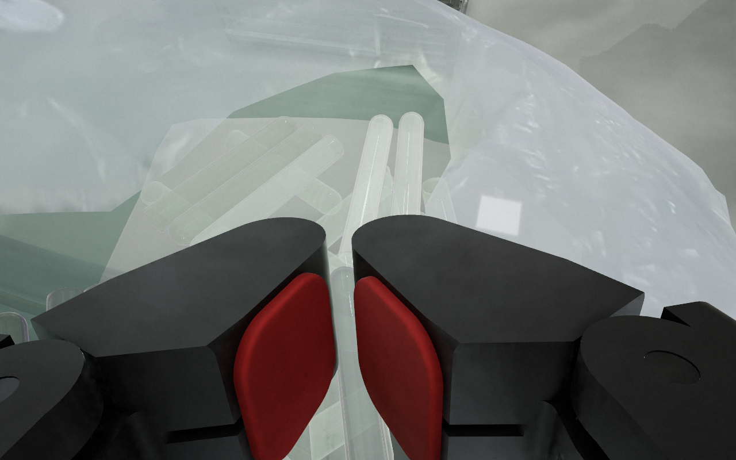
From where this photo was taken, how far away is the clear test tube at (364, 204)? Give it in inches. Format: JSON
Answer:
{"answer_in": 6.1}
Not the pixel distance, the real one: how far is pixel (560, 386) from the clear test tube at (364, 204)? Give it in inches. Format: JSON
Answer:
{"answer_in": 4.0}
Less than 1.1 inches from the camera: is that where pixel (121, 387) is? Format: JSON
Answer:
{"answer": false}
